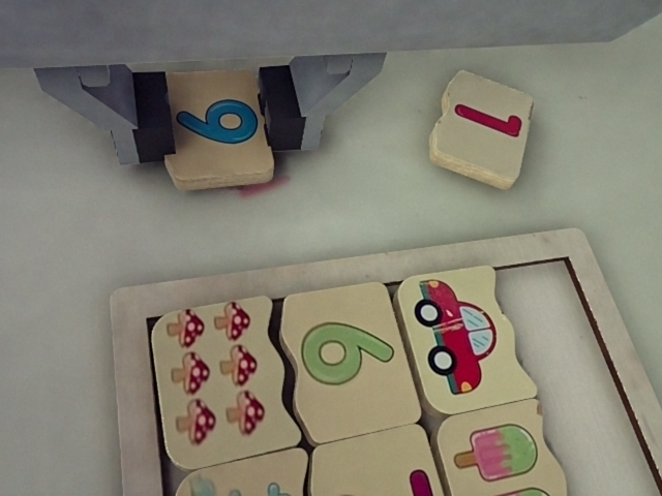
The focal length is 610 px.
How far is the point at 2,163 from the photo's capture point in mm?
161

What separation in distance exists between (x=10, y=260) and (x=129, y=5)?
76mm

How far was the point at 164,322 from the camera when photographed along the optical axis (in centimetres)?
13.9

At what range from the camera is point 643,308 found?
0.171m

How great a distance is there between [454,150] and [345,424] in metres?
0.087

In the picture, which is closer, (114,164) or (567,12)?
(567,12)

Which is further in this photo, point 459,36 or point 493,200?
point 493,200

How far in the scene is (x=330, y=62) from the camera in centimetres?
13.9

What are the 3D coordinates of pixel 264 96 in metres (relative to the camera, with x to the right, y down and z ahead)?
(-0.018, -0.040, 0.163)

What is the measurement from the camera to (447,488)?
0.439 ft

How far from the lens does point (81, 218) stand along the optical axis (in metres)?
0.157

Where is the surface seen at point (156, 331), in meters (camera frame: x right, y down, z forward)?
(-0.039, 0.019, 0.138)

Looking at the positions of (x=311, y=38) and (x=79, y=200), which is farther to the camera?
(x=79, y=200)

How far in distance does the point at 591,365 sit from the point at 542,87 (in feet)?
0.321

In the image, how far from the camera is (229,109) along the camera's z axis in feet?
0.555

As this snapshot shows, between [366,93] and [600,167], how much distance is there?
7.9 cm

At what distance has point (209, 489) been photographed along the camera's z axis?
4.92 inches
